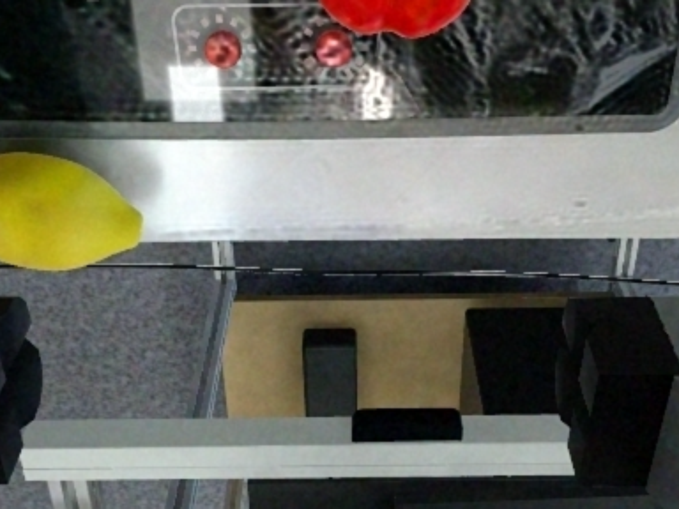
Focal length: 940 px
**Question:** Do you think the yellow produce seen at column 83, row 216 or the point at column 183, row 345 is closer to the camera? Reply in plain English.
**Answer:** Between the yellow produce seen at column 83, row 216 and the point at column 183, row 345, the one that comes first in depth is the yellow produce seen at column 83, row 216.

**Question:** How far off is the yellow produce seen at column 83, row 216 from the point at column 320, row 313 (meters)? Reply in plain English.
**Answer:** The 3D distance between the point at column 320, row 313 and the yellow produce seen at column 83, row 216 comes to 0.740 meters.

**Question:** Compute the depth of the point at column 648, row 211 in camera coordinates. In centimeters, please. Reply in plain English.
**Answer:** The point at column 648, row 211 has a depth from the camera of 34.5 centimeters.

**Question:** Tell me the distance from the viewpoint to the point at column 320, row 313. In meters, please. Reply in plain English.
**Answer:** The point at column 320, row 313 has a depth from the camera of 1.044 meters.

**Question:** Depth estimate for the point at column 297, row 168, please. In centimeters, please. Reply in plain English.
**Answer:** In this image, the depth of the point at column 297, row 168 is roughly 33.7 centimeters.

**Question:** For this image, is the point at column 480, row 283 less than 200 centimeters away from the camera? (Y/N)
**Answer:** Y

